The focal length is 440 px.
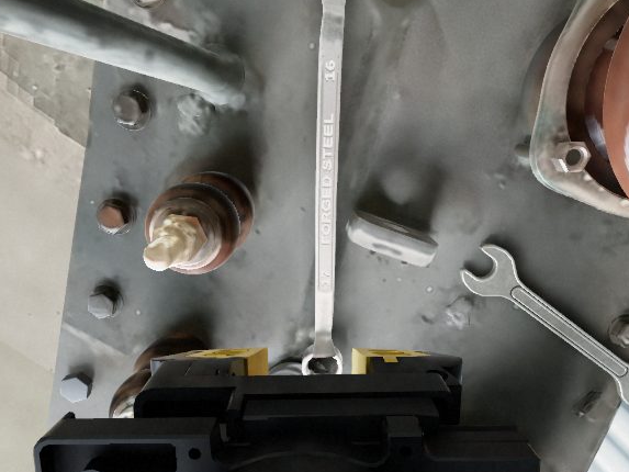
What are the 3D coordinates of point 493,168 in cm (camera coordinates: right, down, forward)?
(11.3, -4.3, 27.7)

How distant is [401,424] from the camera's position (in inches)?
3.35

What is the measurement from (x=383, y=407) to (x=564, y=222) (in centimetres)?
25.0

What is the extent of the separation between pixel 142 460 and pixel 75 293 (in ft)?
0.784

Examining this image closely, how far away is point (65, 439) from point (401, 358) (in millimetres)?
81

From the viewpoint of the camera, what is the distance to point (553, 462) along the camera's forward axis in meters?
0.332

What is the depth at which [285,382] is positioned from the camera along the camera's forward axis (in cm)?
9.9

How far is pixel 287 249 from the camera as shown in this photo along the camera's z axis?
0.287 meters

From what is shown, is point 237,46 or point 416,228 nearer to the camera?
point 237,46

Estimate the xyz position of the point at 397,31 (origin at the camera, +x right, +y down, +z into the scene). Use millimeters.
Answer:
(48, -119, 256)

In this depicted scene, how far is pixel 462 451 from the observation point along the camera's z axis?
8.5cm

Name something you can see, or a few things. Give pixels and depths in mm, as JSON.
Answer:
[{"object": "grey metal lug", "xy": [418, 254], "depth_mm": 252}, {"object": "clamp nut", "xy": [560, 155], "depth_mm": 219}, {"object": "small brown bushing", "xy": [208, 212], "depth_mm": 212}, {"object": "silver open end wrench", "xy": [504, 278], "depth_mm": 289}, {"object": "long grey pipe", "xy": [86, 32], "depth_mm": 184}, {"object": "silver ring spanner", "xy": [326, 58], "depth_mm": 237}]

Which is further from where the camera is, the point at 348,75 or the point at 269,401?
the point at 348,75

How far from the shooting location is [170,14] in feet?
0.825

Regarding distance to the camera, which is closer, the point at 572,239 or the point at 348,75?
the point at 348,75

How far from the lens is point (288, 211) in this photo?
28.1cm

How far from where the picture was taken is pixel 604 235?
0.948 ft

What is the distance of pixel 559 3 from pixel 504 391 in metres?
0.254
